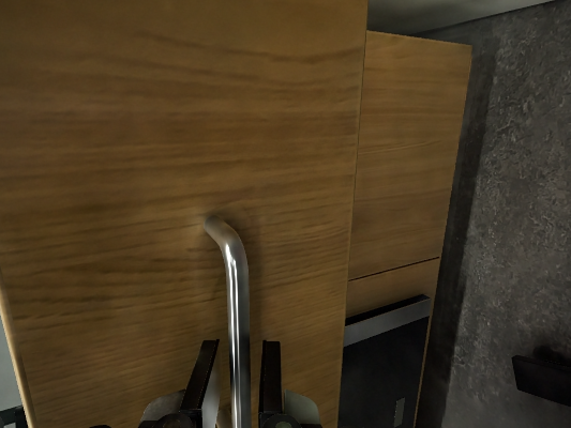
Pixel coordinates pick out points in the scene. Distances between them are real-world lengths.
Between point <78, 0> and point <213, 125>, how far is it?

56 millimeters or so.

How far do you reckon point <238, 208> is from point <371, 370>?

Around 735 millimeters, point to point.

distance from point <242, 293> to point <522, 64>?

About 859 millimeters, straight-line.

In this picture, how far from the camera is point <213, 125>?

Approximately 135 millimeters.

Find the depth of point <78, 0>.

Somewhere near 105 millimeters.

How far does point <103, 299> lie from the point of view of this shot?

Approximately 131 millimeters.

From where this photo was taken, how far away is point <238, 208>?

Approximately 149 millimeters.

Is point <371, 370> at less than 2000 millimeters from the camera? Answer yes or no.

yes

